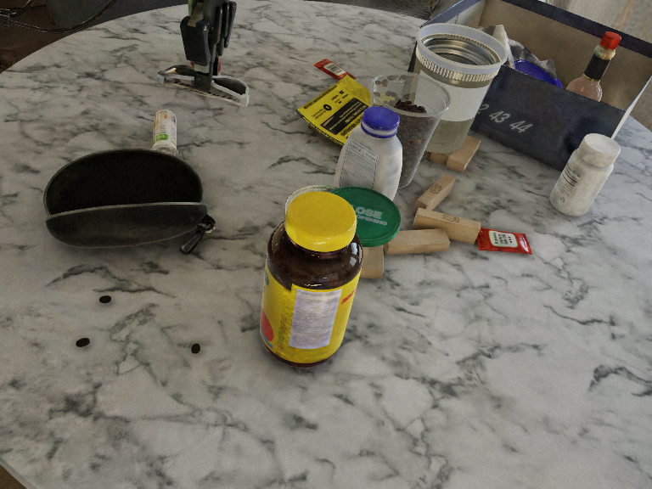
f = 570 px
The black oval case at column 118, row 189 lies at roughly 0.642 m from the camera.
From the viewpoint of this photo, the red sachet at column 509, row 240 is 0.687 m away.
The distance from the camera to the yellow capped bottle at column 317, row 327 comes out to 0.482 m.
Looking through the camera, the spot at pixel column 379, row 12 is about 1.135 m away.
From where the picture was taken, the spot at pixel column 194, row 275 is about 0.591 m away.
